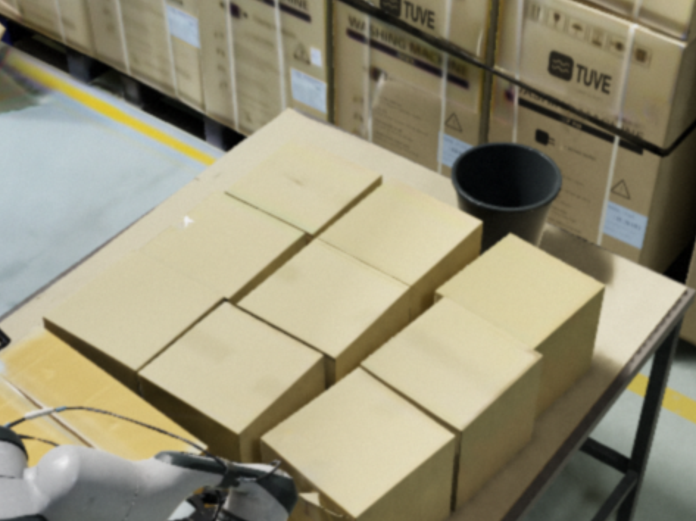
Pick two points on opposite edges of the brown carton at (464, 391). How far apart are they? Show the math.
Actual span ≈ 35.4 cm
Edge pixels: (410, 323), (514, 455)
Span in the image = √((514 - 410)² + (455 - 323)²) = 168 px
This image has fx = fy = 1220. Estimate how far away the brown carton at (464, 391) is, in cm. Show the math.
Distance from the camera = focal length · actual span / span in the image = 1220 · 35.4 / 168 = 257.1 cm
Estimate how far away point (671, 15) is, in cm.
321.4
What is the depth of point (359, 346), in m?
2.48
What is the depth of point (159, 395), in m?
2.36
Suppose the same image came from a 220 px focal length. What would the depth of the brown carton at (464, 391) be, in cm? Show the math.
Distance from the camera = focal length · actual span / span in the image = 220 · 35.4 / 168 = 46.4 cm
